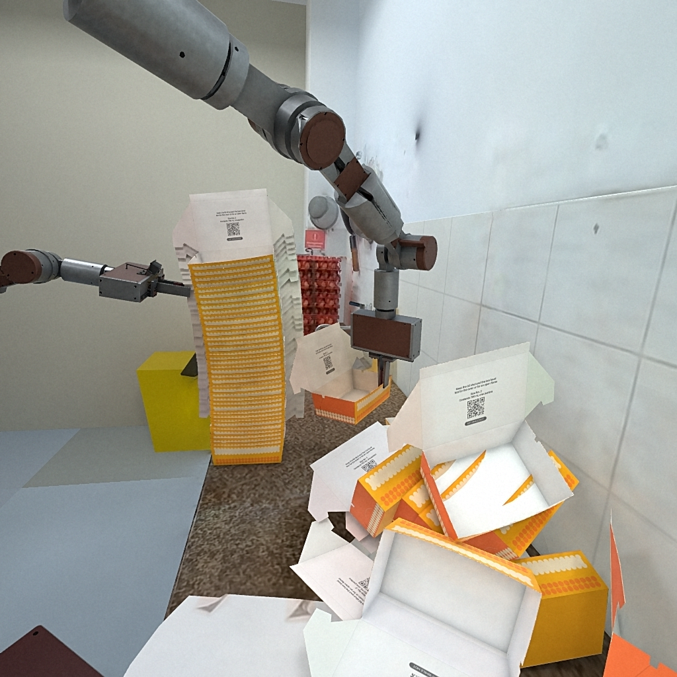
Operator: i need the depth for the grey rounded fixture @ <319, 205>
a) 1.202 m
b) 2.306 m
Robot: b)
Operator: Set the gripper width for the grey rounded fixture @ <319, 205>: how wide is it?
a) 0.184 m
b) 0.102 m
Robot: a)
